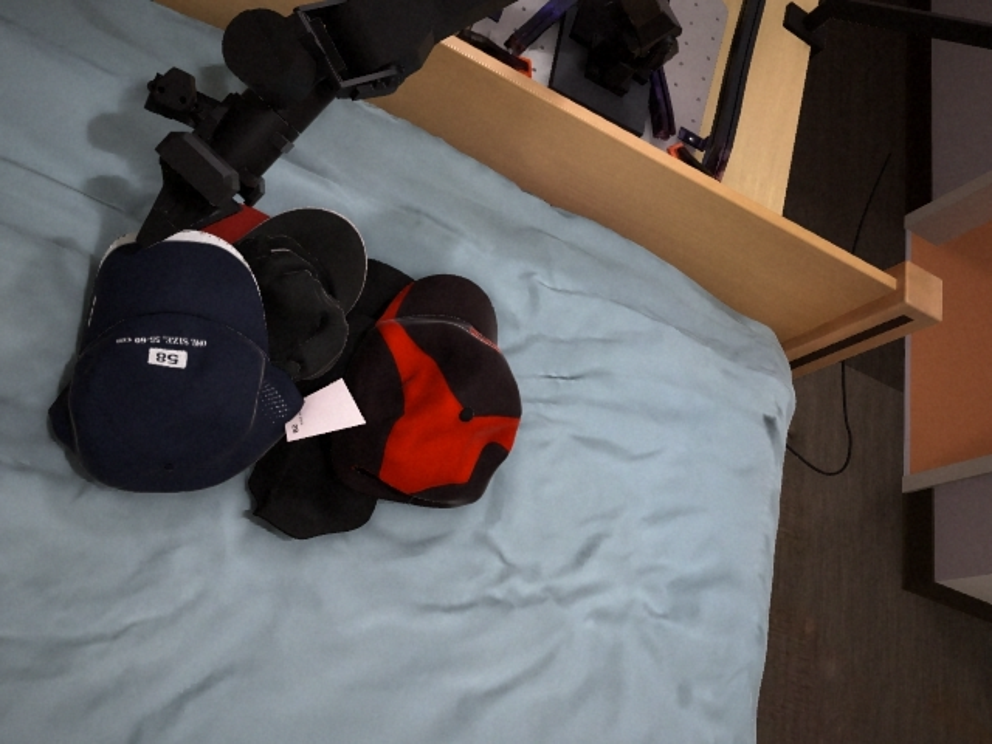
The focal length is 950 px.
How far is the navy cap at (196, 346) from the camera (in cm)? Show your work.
True size ≈ 23.2 cm
Edges: (145, 492), (232, 248)
Apparent size = √((232 - 145)² + (492 - 248)²) = 259 px
Depth = focal length × true size / apparent size = 950 × 23.2 / 259 = 85.1 cm
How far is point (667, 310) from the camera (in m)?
1.207
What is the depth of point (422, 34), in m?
0.782
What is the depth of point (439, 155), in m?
1.089
